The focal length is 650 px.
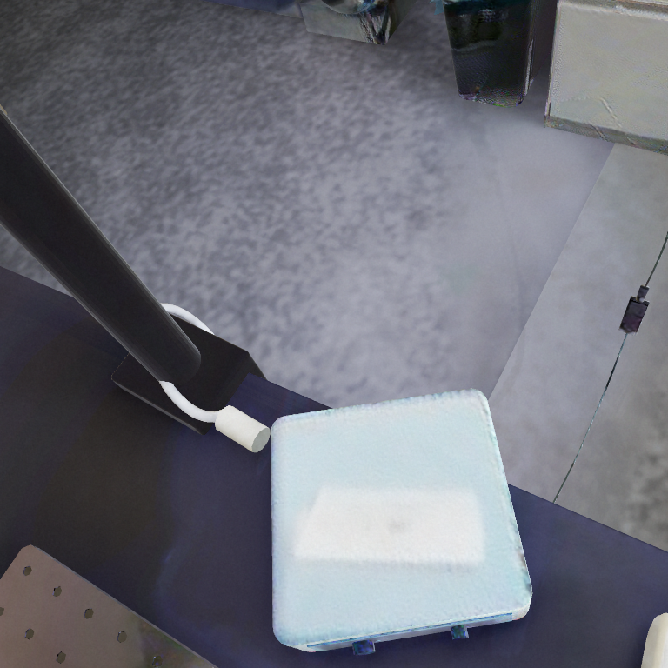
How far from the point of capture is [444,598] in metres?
0.299

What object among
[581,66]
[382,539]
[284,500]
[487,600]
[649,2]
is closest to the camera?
[487,600]

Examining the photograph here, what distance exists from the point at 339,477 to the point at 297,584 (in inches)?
2.19

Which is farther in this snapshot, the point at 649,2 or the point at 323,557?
the point at 649,2

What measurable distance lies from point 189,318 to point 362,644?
1.030 ft

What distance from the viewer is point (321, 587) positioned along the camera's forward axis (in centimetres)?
31.3

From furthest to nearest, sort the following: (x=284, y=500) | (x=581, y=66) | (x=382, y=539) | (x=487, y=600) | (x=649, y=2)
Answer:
(x=581, y=66), (x=649, y=2), (x=284, y=500), (x=382, y=539), (x=487, y=600)

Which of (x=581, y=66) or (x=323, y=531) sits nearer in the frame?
(x=323, y=531)

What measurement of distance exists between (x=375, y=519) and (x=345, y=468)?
3.1 cm

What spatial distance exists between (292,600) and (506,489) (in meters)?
0.116

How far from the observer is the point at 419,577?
30.6cm

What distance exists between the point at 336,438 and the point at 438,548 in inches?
3.06

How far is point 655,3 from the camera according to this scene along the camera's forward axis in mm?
1146

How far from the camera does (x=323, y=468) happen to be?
0.343 meters

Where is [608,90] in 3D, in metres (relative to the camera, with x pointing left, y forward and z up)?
(-0.552, 1.311, 0.490)

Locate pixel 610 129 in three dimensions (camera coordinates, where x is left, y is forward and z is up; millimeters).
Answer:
(-586, 1385, 435)

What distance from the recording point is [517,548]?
0.994 feet

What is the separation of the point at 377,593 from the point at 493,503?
2.75 inches

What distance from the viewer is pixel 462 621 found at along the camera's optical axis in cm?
30.1

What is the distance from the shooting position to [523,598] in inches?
11.49

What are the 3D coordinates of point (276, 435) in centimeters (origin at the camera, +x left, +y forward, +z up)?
(3.2, 35.9, -5.6)

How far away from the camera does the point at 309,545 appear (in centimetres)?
32.4

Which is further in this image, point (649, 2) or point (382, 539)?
point (649, 2)
